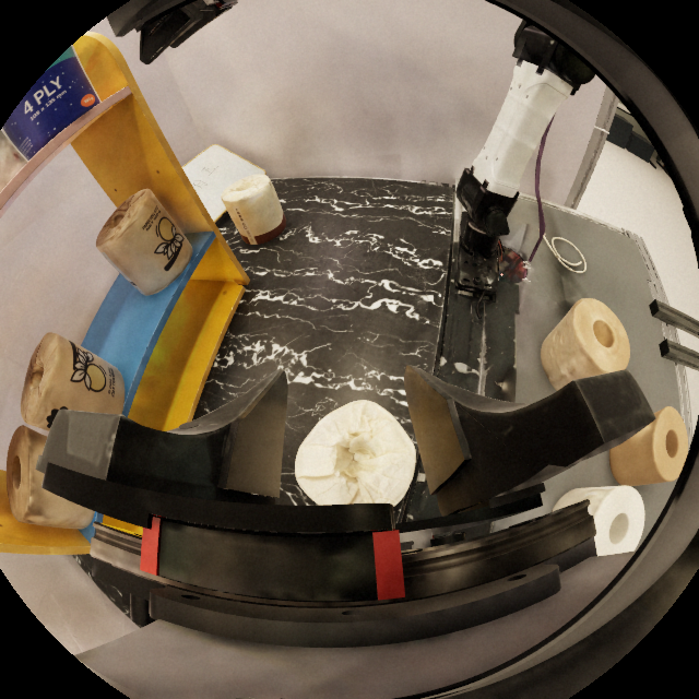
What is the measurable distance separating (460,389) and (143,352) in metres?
0.364

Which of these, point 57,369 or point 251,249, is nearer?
point 57,369

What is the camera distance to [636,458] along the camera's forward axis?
22.5 centimetres

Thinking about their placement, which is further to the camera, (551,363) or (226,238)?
(226,238)

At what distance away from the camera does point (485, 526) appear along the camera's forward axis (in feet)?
0.946

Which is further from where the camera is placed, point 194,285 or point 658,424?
point 194,285

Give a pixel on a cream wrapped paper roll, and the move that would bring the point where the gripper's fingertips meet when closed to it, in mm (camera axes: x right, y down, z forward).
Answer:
(375, 472), offset (23, 100, 93)

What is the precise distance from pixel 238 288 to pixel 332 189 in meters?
0.344

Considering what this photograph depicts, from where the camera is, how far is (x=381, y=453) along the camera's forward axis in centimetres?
24.0

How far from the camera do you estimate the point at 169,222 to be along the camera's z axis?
0.996 feet

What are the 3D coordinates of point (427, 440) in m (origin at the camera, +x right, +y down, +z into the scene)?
(0.034, 0.040, 0.116)

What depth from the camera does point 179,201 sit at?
0.326 meters

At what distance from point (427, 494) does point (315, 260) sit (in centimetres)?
43.3

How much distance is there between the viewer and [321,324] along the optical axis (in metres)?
0.448

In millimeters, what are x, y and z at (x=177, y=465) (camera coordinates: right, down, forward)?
(-35, 24, 47)

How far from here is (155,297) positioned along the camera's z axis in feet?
1.106

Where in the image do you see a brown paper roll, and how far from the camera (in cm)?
(137, 241), 26.1 cm

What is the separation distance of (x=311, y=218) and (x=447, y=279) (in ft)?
1.046

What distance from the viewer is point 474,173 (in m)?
0.324
